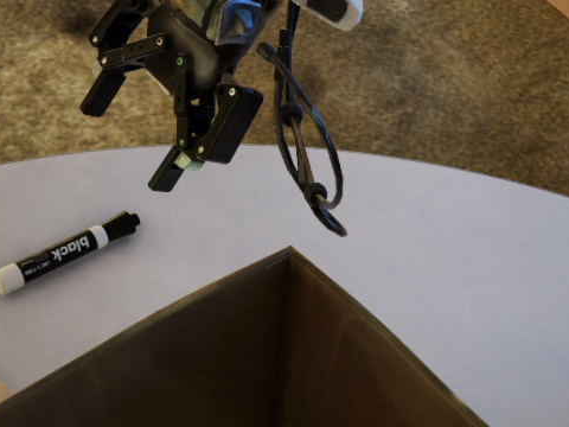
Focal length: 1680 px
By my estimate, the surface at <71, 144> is 2.36 metres from the camera.
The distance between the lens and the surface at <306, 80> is 2.50 metres.
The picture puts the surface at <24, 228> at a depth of 1.29 metres.
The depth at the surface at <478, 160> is 2.42 metres.
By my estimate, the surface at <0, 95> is 2.41 metres from the camera.
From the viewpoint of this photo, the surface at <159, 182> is 1.20 metres away.
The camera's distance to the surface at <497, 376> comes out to 1.23 metres.
